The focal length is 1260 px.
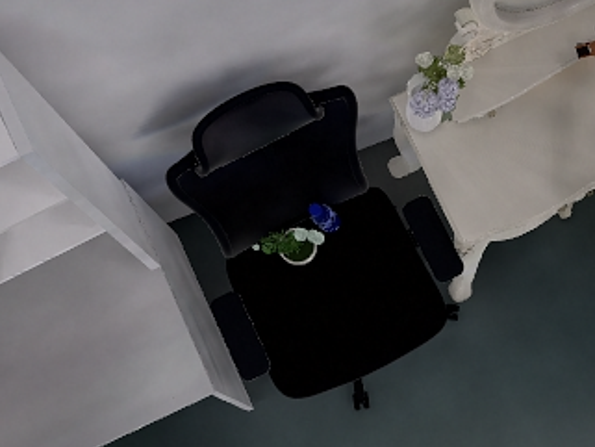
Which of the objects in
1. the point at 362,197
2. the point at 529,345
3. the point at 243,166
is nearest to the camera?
the point at 243,166

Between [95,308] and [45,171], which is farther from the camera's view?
[95,308]

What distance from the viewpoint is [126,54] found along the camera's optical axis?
2.765m

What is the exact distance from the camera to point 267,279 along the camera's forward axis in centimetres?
361.5

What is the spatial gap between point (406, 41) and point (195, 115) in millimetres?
587

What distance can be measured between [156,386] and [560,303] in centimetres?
139.2

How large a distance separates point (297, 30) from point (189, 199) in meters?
0.550

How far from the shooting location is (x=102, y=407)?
3.265 m

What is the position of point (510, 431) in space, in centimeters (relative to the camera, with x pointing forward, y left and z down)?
(389.0, -66.3, 64.6)

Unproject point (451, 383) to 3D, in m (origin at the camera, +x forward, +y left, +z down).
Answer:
(3.939, -0.483, 0.501)

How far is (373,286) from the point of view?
3580 mm

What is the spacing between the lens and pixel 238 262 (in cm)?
363.4

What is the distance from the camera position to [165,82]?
2994 mm

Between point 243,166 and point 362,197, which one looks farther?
point 362,197

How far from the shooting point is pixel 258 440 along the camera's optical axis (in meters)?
3.963

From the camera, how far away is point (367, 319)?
3.562m

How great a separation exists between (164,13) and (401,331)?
4.279 ft
